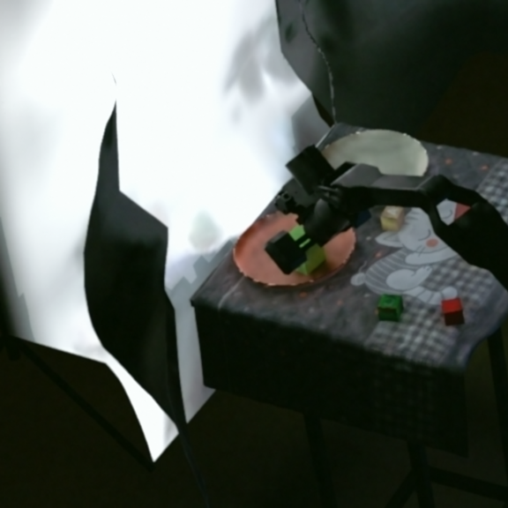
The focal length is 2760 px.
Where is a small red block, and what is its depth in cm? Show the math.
Position in the image: (450, 308)
Endpoints: (450, 299), (455, 325)
Size in the image = √((455 - 450)² + (325 - 299)²) = 26 px
True size ≈ 4.1 cm
Depth = focal length × true size / size in the image = 2760 × 4.1 / 26 = 435.2 cm
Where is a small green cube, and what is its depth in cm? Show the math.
Position in the image: (386, 305)
Endpoints: (390, 320), (391, 294)
Size in the image = √((391 - 390)² + (320 - 294)²) = 26 px
True size ≈ 4.1 cm
Depth = focal length × true size / size in the image = 2760 × 4.1 / 26 = 435.2 cm
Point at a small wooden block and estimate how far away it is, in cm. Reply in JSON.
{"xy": [392, 214], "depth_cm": 446.7}
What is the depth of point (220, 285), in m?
4.432
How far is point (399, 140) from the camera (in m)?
4.642
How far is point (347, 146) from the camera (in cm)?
465.5
